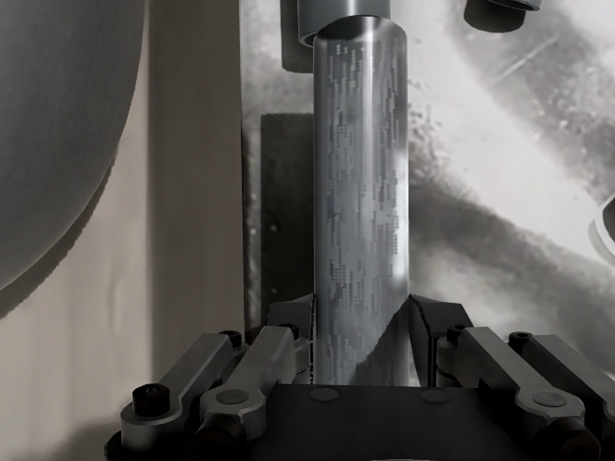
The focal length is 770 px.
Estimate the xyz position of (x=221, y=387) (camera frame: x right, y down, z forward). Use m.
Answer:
(-0.015, 0.027, 0.132)

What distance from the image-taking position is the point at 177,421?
0.123m

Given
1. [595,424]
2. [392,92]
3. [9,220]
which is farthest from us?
[9,220]

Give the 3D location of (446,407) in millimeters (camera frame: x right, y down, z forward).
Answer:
(25, 32, 139)

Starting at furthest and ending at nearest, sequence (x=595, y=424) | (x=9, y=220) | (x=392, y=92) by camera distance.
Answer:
(x=9, y=220)
(x=392, y=92)
(x=595, y=424)

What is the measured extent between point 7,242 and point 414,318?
0.254 metres

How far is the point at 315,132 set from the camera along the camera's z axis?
0.226m

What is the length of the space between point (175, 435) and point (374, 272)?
0.104 metres

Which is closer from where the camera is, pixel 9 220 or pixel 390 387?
pixel 390 387

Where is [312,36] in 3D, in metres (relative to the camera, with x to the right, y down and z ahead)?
(0.002, -0.071, 0.277)

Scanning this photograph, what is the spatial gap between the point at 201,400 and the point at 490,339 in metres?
0.060

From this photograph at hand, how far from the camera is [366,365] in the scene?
0.711 feet

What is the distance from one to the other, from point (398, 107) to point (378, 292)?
2.10 inches

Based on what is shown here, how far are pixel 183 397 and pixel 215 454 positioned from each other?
1.4 centimetres

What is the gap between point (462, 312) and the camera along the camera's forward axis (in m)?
0.196

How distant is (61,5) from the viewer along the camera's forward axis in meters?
0.344

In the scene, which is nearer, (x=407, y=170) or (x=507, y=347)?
(x=507, y=347)

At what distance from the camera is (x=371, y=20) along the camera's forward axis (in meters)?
0.215

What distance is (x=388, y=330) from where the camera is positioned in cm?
21.8

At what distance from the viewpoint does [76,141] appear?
392 millimetres

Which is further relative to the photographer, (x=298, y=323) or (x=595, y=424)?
(x=298, y=323)

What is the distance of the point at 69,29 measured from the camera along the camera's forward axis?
352 millimetres
